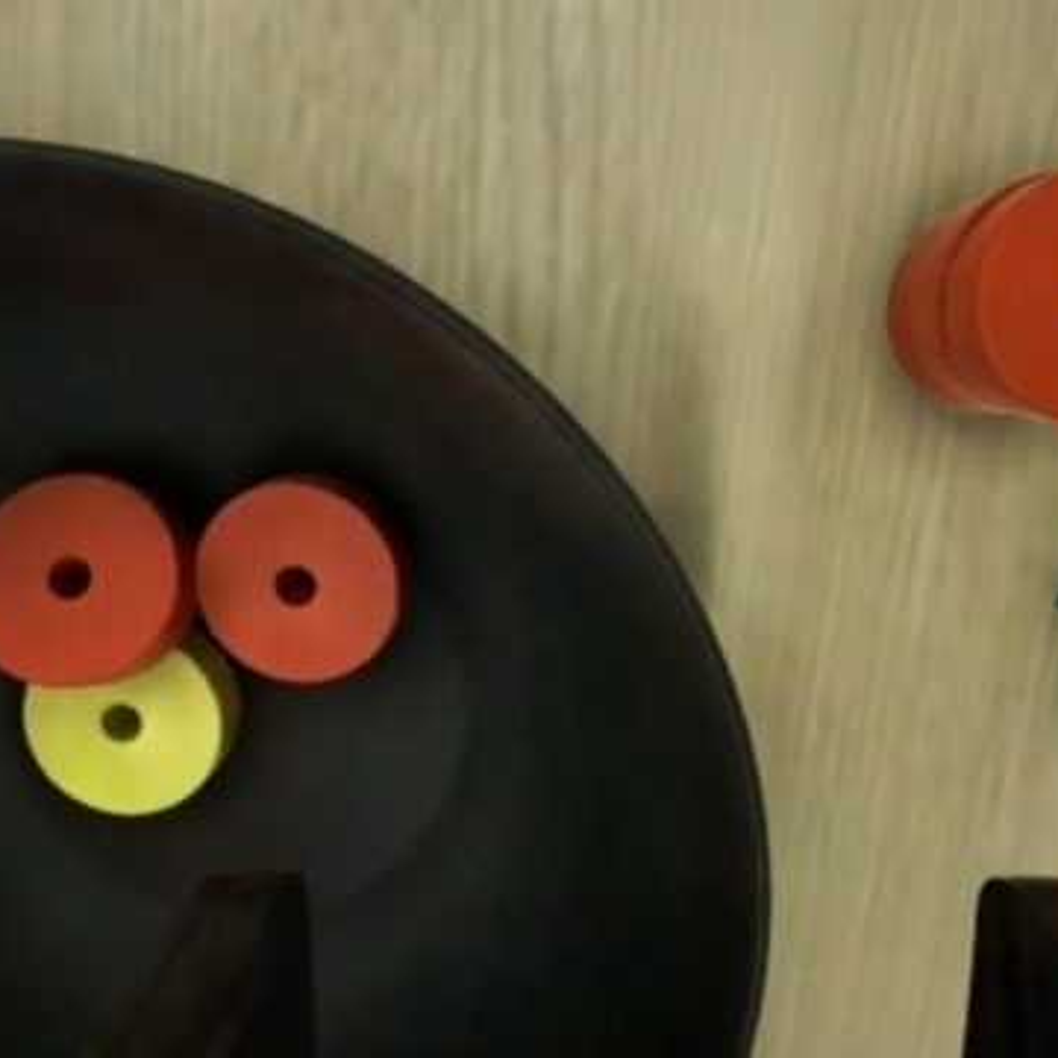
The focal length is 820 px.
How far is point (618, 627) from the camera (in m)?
0.121
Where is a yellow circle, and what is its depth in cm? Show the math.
Position in the image: (201, 680)
Edges: (41, 767), (237, 695)
Span in the image = sqrt((237 - 41)^2 + (767 - 695)^2) = 209 px
Real span ≈ 3.6 cm
Depth = focal length * real span / span in the image = 820 * 3.6 / 209 = 14.1 cm
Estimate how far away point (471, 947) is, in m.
0.154
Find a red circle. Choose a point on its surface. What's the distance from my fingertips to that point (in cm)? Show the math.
Where the fingertips would meet: at (633, 952), depth ≈ 6.8 cm
Red circle: at (139, 612), depth ≈ 13.5 cm
Ahead = object depth - fingertip depth = 13.5 - 6.8 = 6.7 cm
Right of the fingertips ≈ -7.3 cm
Down from the fingertips ≈ -2.2 cm
Total distance = sqrt(ahead^2 + right^2 + down^2) = sqrt(6.7^2 + (-7.3)^2 + (-2.2)^2) = 10.1 cm
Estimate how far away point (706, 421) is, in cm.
15.0
